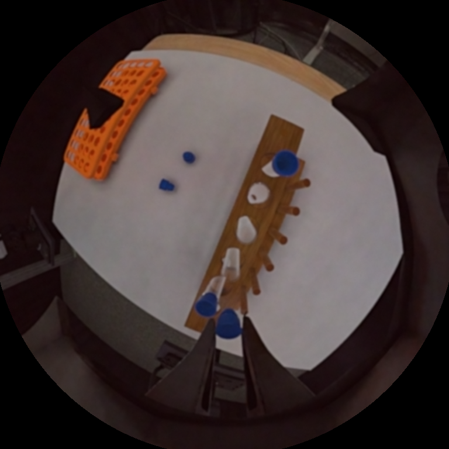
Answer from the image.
Which way and how far, on each of its three axes, should the hand travel to reach the orange plastic test tube rack at (140, 82)? No need to be exact.
0.14 meters to the left, 0.25 meters up and 0.15 meters forward from the fingertips.

how far in front of the tool tip is the clear test tube at (233, 258), along the approach
No need to be exact.
It's 0.05 meters.

how much do i slide the jaws over and up or down so they're lined up on the clear test tube at (233, 258)
No need to be exact.
That's 0.00 meters to the right and 0.02 meters up.

